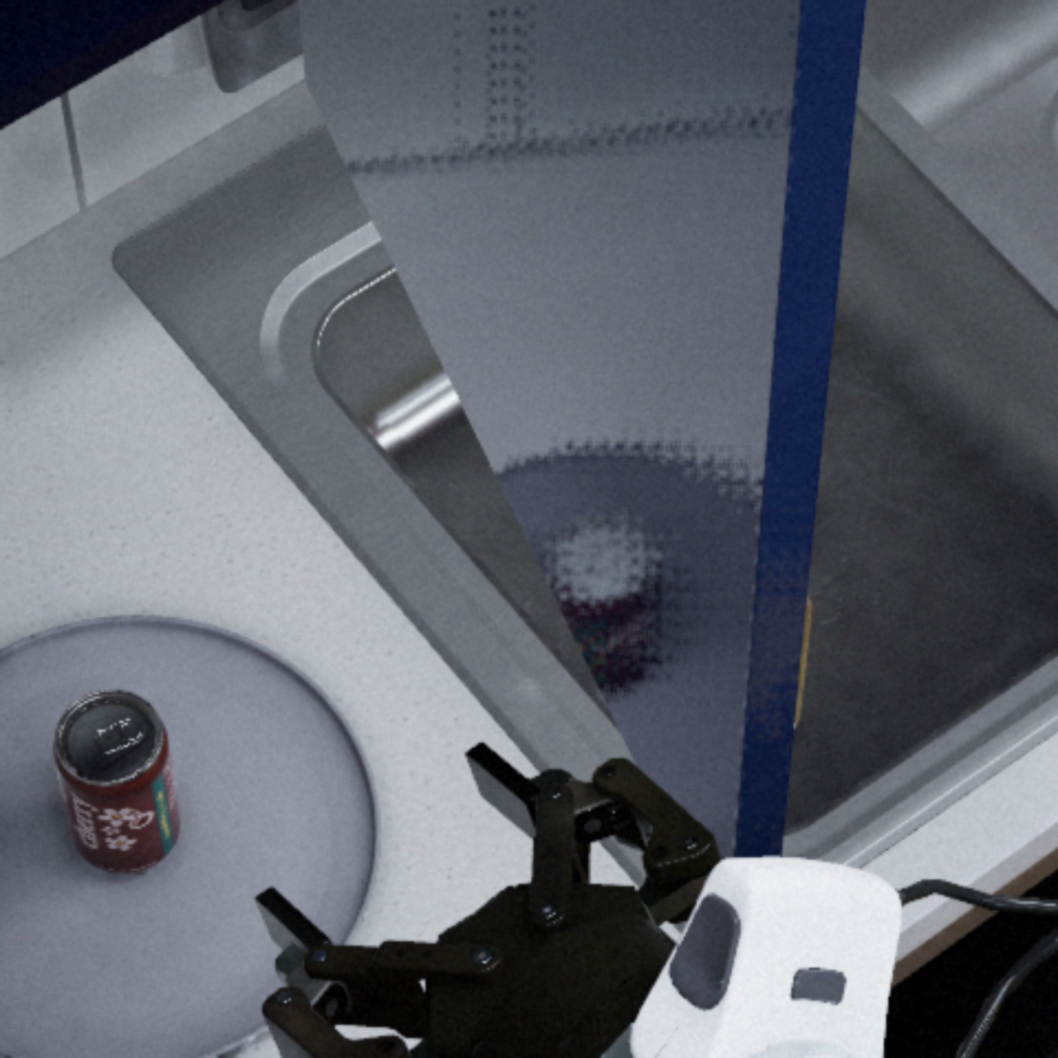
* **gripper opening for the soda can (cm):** 6
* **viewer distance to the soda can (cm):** 214
